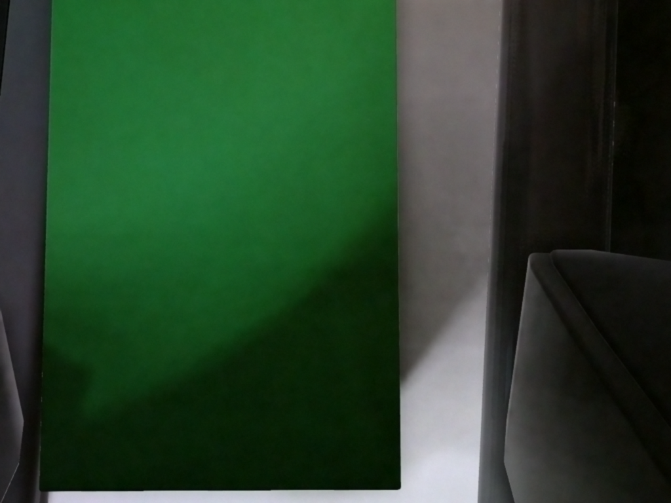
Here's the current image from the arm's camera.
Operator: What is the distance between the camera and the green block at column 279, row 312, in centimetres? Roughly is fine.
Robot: Approx. 6 cm
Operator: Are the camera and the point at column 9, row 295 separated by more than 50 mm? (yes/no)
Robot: Yes
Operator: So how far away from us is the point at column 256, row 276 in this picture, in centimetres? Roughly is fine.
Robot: Approx. 6 cm
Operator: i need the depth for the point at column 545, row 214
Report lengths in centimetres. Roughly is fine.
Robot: Approx. 9 cm
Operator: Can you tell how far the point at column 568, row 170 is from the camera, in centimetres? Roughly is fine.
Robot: Approx. 9 cm
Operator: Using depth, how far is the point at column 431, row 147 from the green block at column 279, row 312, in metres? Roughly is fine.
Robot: Approx. 0.05 m
